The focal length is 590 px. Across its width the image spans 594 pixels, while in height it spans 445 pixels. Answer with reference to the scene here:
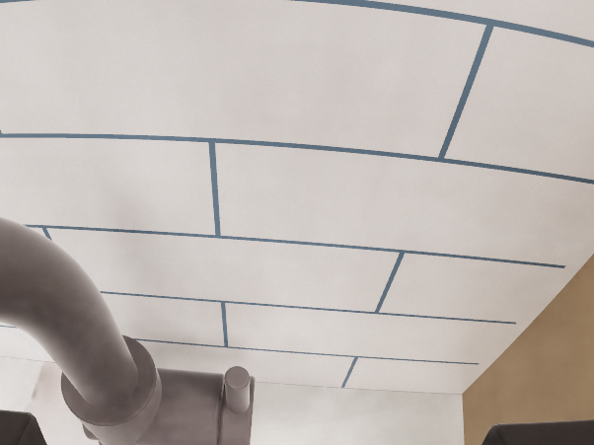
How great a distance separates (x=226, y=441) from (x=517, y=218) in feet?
0.38

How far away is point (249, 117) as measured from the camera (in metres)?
0.12

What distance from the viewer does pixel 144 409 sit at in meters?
0.17

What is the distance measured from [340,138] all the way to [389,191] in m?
0.02

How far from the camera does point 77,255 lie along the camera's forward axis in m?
0.17

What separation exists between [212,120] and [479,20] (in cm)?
5.6

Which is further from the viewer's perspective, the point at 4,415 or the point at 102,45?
the point at 102,45

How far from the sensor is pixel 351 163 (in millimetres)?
129

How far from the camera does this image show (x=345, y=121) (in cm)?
11.9

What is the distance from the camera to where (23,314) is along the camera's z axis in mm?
104

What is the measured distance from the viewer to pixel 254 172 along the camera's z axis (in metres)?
0.13

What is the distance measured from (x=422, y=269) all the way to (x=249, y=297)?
0.06 meters

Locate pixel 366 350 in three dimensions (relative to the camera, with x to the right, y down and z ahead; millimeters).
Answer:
(26, 47, 213)

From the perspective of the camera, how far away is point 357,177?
0.435 ft

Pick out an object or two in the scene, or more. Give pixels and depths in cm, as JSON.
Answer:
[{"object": "tap lever", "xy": [231, 411], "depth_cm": 18.5}]

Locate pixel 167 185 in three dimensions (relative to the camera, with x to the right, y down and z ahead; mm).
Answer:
(-31, -9, 138)
